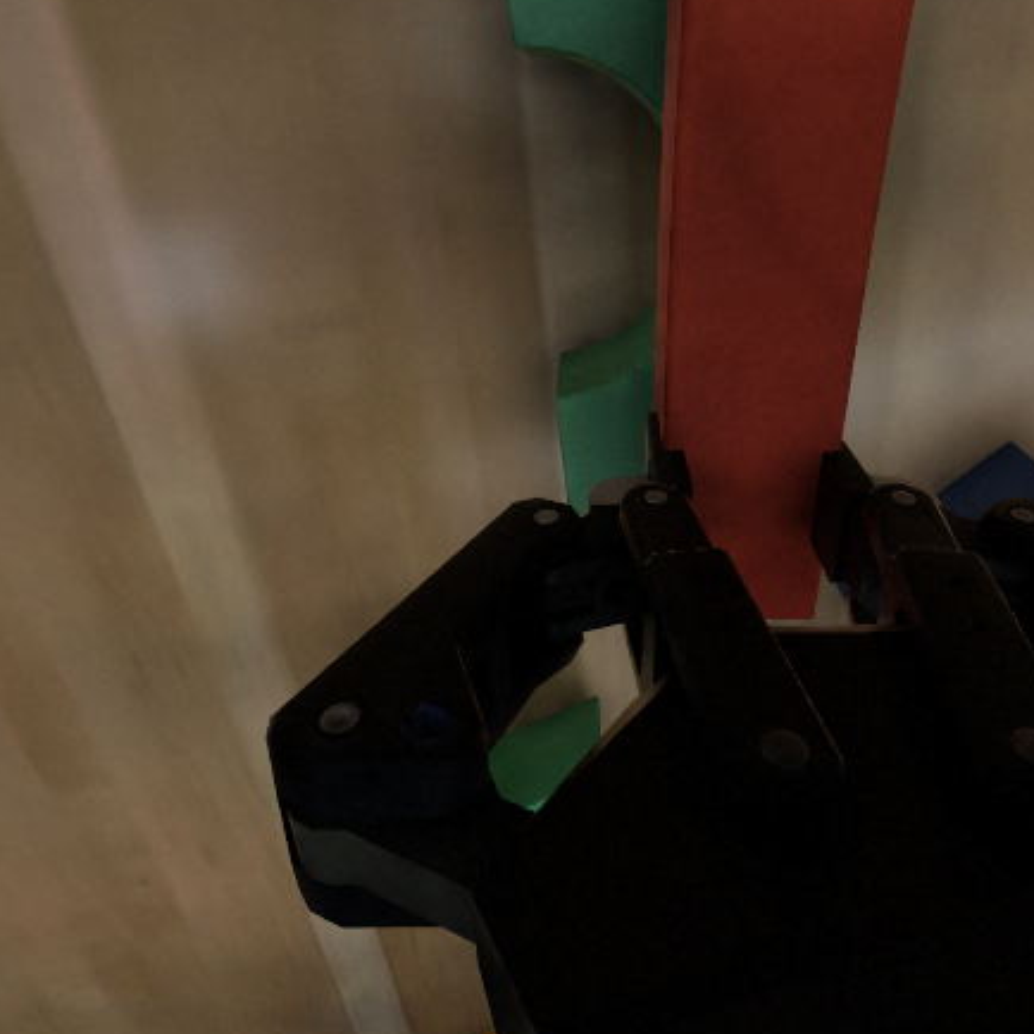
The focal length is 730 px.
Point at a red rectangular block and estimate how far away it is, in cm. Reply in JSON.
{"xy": [782, 39], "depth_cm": 11.5}
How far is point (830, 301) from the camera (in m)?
0.134
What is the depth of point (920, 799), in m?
0.074
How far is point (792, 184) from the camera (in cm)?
12.5
